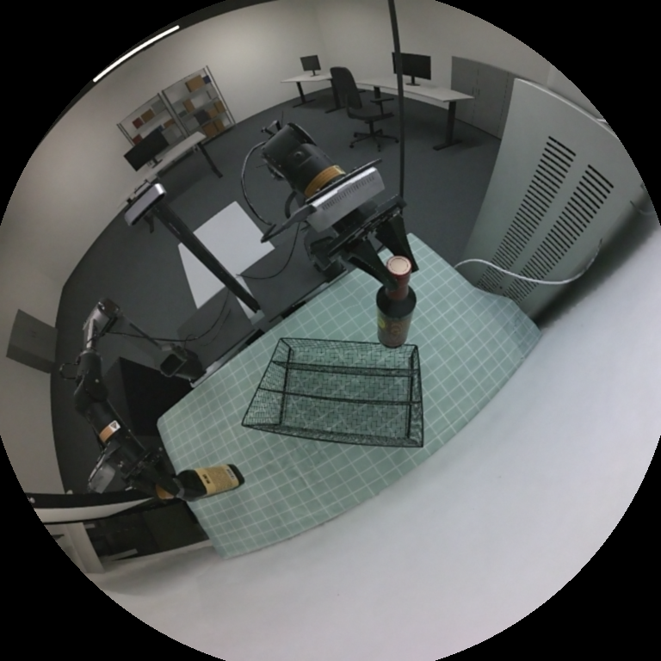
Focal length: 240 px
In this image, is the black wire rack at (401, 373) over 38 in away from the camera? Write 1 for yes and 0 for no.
0
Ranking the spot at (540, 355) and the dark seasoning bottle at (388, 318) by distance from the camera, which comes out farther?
the spot at (540, 355)
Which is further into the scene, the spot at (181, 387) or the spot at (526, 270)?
the spot at (181, 387)
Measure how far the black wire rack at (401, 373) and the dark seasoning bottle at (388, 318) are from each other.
9.6 in
